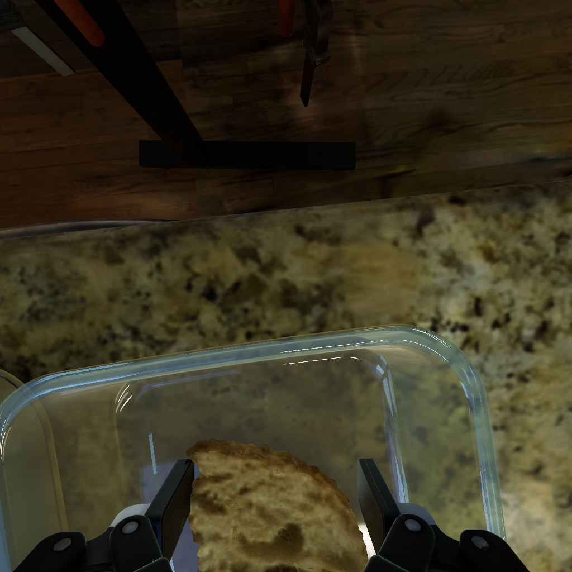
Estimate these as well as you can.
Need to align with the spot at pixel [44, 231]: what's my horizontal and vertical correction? left by 0.188 m / up by 0.129 m
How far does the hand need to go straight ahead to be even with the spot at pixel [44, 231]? 0.101 m
